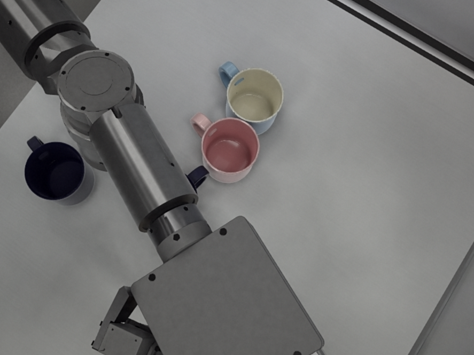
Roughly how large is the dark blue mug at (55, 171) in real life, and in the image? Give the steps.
Physical size ≈ 10.3 cm
Edges: (25, 164), (94, 181)
Size in pixels = √((94 − 25)² + (181 − 164)²) = 71 px
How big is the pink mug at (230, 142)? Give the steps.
Physical size ≈ 8.0 cm
Edges: (202, 151), (256, 134)
Size in pixels = √((256 − 202)² + (151 − 134)²) = 57 px
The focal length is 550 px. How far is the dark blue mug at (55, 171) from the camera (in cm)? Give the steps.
Depth = focal length × physical size ÷ size in pixels = 550 × 10.3 ÷ 71 = 79.8 cm
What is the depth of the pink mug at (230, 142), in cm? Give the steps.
Depth = focal length × physical size ÷ size in pixels = 550 × 8.0 ÷ 57 = 77.2 cm
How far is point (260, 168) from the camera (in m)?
0.858
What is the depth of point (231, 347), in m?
0.360
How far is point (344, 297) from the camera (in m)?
0.825
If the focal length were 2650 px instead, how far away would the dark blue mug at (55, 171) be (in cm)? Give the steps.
Depth = focal length × physical size ÷ size in pixels = 2650 × 10.3 ÷ 71 = 384.4 cm
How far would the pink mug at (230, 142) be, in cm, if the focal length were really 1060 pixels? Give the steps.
Depth = focal length × physical size ÷ size in pixels = 1060 × 8.0 ÷ 57 = 148.8 cm
